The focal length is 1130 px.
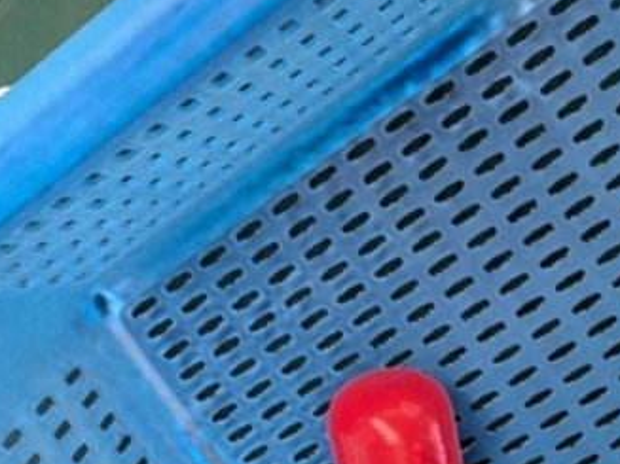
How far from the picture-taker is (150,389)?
11.86 inches

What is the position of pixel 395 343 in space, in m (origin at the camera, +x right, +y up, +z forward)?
(0.022, -0.029, 0.295)

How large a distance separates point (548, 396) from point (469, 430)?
2.2 centimetres

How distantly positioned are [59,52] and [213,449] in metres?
0.149

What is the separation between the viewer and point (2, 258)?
0.217 metres

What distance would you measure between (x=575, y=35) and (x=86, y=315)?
0.466 feet

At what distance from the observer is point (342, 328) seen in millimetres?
295

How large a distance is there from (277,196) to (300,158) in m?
0.011

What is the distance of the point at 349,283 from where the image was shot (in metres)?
0.292

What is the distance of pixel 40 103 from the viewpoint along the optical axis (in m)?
0.186

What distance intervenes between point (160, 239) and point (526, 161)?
9.4cm

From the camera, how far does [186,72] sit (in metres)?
0.186

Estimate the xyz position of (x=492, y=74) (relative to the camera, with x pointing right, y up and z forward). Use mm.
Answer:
(44, 38, 278)

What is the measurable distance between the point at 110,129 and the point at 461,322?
0.132 metres

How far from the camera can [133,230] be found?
267 millimetres

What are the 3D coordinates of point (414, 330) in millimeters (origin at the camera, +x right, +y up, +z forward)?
(27, -26, 293)

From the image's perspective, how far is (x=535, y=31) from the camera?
0.903 ft

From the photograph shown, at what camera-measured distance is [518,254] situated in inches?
11.31
